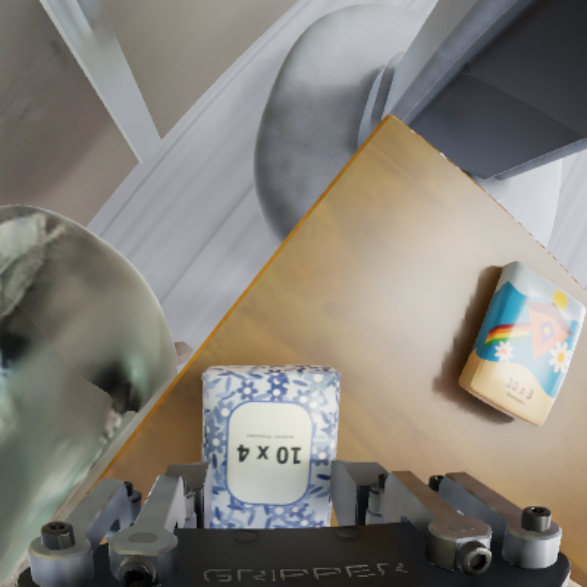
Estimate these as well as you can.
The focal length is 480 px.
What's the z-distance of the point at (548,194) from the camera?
77.3 cm.

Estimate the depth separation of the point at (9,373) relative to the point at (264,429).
20.1 cm.

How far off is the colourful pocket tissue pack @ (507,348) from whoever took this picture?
21.0 cm.

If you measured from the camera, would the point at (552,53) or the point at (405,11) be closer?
The point at (552,53).

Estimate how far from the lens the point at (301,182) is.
72.7 cm.

